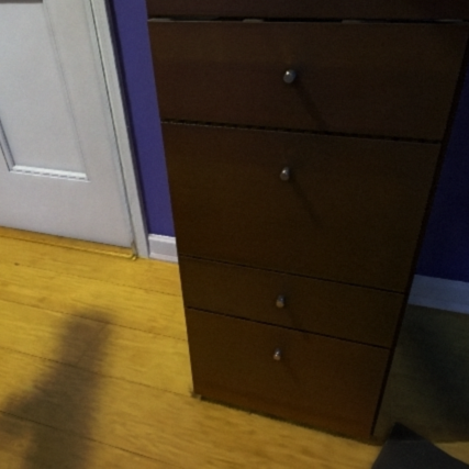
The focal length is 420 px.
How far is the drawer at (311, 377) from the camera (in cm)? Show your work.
Actual size ≈ 34.6 cm
Edge pixels: (189, 349), (378, 393)
Size in the image = √((378 - 189)² + (393 - 349)²) = 194 px
Depth = focal length × actual size / size in the image = 420 × 34.6 / 194 = 74.9 cm
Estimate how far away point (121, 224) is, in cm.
127.9
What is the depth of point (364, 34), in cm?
44.0
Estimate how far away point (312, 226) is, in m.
0.581
